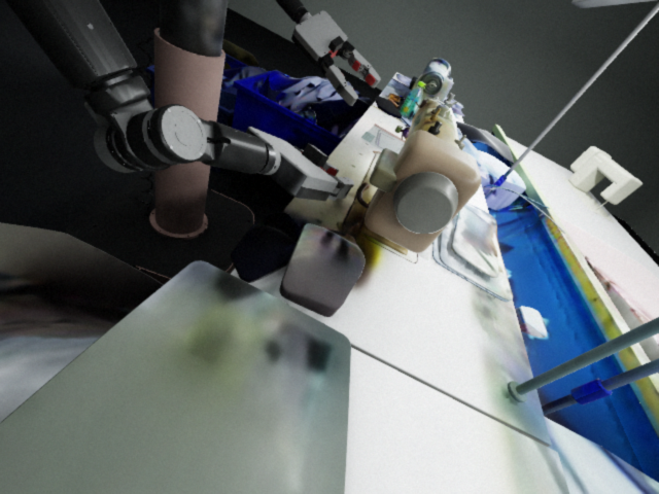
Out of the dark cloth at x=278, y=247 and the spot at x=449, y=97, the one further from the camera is the spot at x=449, y=97.
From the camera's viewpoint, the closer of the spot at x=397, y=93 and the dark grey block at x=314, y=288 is the dark grey block at x=314, y=288.
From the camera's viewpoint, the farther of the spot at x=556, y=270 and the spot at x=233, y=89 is the spot at x=233, y=89.
